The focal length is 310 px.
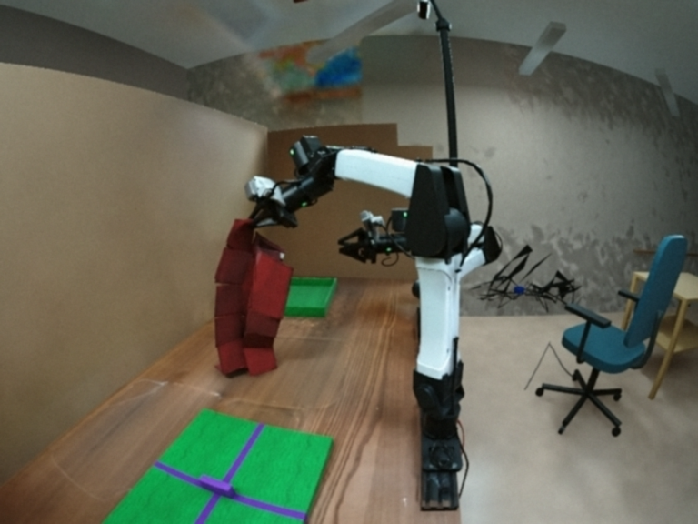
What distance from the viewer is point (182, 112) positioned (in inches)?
32.30

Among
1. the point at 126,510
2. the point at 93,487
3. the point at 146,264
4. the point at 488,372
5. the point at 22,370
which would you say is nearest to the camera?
the point at 126,510

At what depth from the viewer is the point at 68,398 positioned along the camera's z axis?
44.1 cm

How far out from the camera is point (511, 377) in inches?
70.80

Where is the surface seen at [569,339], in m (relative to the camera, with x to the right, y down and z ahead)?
(1.179, 0.416, 1.318)

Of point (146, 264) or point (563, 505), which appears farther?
point (563, 505)

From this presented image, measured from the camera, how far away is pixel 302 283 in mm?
1434

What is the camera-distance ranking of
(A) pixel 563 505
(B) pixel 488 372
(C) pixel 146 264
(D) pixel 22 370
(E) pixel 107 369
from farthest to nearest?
1. (B) pixel 488 372
2. (A) pixel 563 505
3. (C) pixel 146 264
4. (E) pixel 107 369
5. (D) pixel 22 370

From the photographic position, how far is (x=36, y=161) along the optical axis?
0.369m

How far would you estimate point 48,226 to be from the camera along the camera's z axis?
0.422 m

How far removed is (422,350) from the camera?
47.2cm

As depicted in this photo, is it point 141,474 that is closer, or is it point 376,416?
point 141,474

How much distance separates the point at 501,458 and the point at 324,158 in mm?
1523

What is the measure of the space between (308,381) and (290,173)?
108.7 centimetres

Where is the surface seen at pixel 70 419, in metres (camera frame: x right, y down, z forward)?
(-0.639, 0.362, 0.432)

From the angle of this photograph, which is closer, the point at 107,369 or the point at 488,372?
the point at 107,369

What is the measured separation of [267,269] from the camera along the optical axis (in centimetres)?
64.2

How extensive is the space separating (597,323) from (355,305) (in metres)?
1.106

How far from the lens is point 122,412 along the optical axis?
524 millimetres

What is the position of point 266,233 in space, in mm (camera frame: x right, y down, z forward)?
(-421, -147, 1535)

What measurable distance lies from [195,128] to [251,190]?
1.925 feet

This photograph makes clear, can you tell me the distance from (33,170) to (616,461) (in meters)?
2.388

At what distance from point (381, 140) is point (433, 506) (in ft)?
4.563
